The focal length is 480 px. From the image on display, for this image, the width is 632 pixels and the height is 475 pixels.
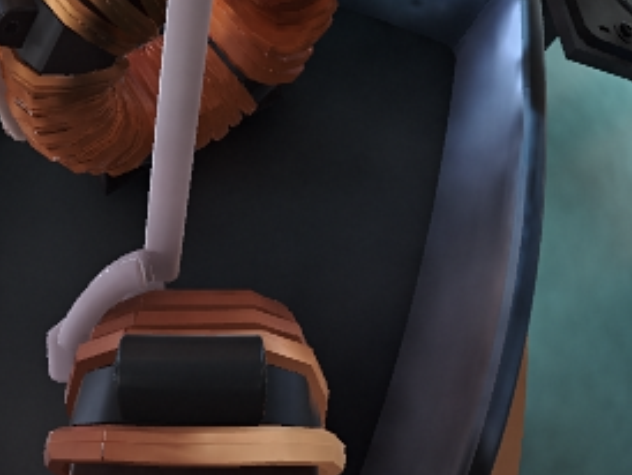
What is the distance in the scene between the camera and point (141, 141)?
0.143 metres

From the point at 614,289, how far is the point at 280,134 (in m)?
1.233

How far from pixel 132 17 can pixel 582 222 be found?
1.286 metres

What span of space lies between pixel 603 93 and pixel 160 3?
158.3 centimetres

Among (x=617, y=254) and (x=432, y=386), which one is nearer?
(x=432, y=386)

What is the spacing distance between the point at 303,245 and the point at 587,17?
0.752 ft

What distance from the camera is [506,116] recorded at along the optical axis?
162 mm

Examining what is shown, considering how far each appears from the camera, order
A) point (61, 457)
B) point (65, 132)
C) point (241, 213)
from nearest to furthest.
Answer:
point (61, 457)
point (65, 132)
point (241, 213)

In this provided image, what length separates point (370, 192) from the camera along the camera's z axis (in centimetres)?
19.9

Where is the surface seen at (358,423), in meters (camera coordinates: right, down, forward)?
(0.018, 0.069, 0.173)

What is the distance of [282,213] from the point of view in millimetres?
189

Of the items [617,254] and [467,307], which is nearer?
[467,307]

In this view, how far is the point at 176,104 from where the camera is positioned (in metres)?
0.080

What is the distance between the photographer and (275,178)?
19.2 centimetres

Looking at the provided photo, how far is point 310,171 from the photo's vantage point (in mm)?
196

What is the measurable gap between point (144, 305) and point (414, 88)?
0.176m

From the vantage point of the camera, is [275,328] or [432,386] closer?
[275,328]

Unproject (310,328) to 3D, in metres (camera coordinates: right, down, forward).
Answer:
(-0.002, 0.034, 0.179)

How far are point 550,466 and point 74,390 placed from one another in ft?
3.874

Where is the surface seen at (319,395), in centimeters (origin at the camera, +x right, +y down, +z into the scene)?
(0.1, 2.7, 7.9)

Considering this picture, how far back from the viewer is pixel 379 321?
184 mm

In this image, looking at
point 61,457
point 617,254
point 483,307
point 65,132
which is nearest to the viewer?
point 61,457

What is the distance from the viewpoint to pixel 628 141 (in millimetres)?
1263
